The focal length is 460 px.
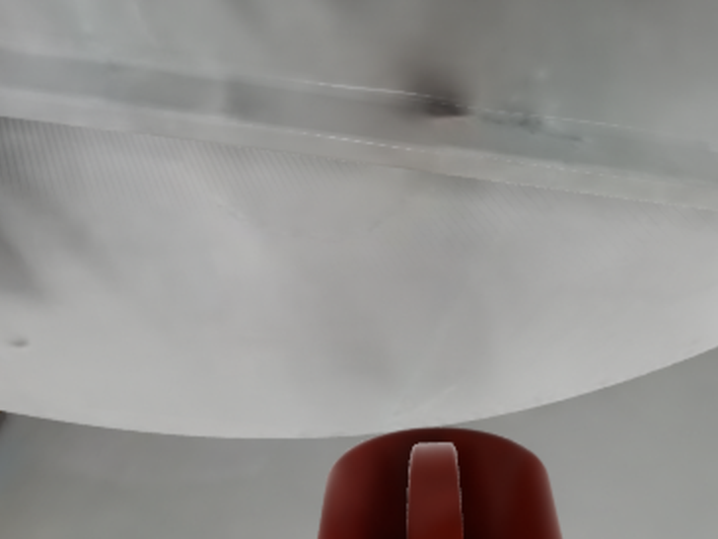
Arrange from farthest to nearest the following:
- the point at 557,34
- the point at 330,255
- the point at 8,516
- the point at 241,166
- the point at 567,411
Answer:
the point at 8,516
the point at 567,411
the point at 330,255
the point at 241,166
the point at 557,34

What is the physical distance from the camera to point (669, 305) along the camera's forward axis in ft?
0.827

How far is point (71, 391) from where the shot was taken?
379mm

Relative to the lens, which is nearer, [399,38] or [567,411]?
[399,38]

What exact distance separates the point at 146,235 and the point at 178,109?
0.345 feet

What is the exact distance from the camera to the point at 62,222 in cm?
25.4

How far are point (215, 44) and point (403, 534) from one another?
173mm

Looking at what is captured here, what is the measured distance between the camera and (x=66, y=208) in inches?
9.69

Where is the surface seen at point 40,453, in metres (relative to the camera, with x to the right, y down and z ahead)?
(-0.455, 0.255, 0.794)

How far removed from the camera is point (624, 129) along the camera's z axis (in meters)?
0.172

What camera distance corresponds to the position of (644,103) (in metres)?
0.164

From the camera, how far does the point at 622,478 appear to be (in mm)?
460

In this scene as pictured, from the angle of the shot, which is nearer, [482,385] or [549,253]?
[549,253]

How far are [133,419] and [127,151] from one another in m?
0.259

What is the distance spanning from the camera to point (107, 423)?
411mm

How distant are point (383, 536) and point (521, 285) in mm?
159

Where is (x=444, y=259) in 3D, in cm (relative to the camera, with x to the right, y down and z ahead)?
(4.9, -0.8, 24.4)

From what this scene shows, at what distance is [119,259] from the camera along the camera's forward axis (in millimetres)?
270

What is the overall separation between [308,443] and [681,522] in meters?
0.411

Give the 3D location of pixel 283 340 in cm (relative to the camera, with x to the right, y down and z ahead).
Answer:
(-4.4, 4.1, 31.1)

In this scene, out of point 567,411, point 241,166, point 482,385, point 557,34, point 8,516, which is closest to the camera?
point 557,34

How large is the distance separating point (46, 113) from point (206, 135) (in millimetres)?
55

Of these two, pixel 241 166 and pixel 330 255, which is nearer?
pixel 241 166
